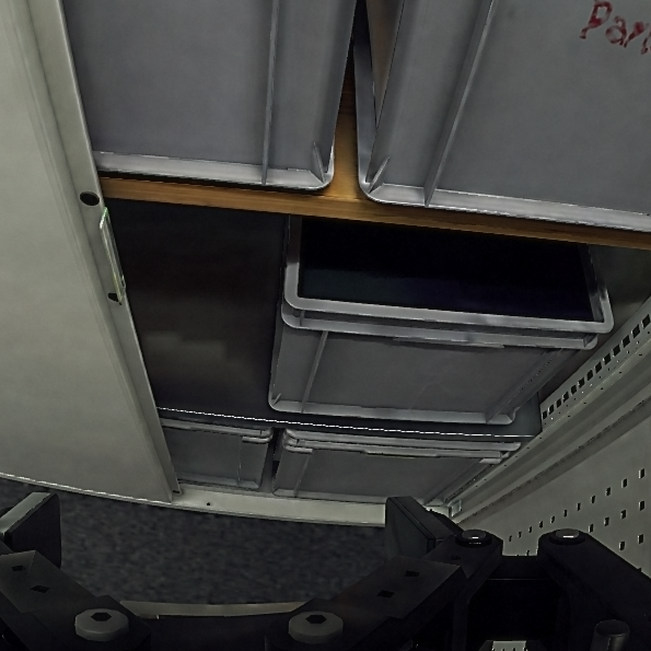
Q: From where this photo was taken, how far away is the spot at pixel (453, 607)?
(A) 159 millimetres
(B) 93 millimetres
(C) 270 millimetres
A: B
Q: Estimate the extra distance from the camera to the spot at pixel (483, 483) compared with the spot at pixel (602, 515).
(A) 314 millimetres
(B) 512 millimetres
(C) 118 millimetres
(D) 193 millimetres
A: B
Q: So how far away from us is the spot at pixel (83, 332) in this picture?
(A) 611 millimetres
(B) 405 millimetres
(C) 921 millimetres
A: A
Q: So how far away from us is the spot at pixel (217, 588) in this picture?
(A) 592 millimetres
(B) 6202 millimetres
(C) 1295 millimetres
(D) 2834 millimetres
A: C
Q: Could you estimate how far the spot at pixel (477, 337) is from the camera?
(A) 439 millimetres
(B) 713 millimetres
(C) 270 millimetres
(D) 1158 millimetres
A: B
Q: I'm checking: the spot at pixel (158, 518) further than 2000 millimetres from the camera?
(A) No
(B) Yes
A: A
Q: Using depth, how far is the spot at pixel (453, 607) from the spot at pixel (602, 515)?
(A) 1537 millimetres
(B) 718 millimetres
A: B
